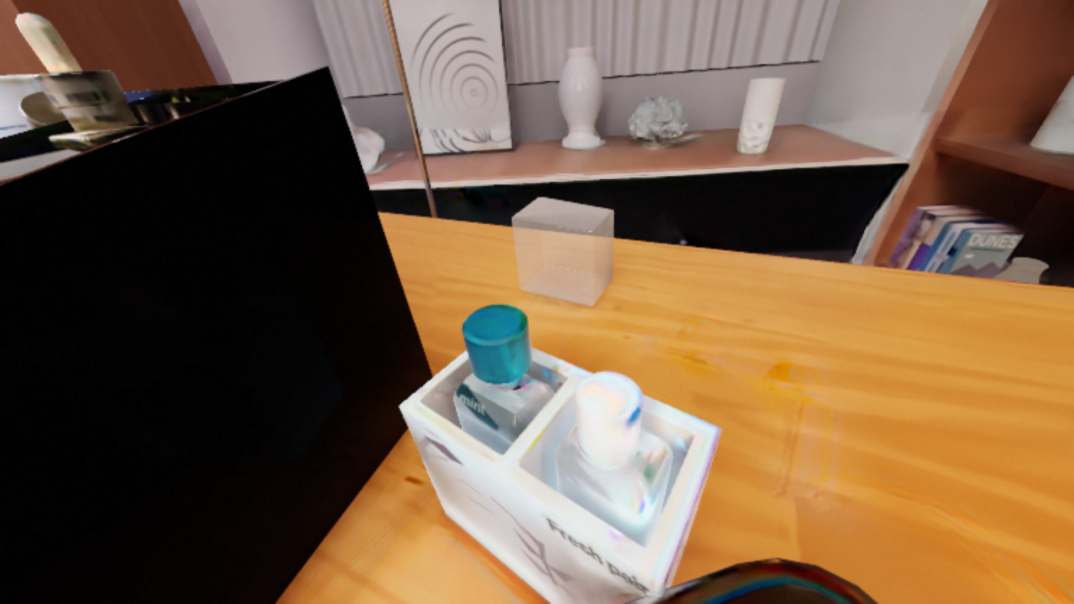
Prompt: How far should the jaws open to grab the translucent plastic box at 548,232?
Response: Roughly 4.2 inches.

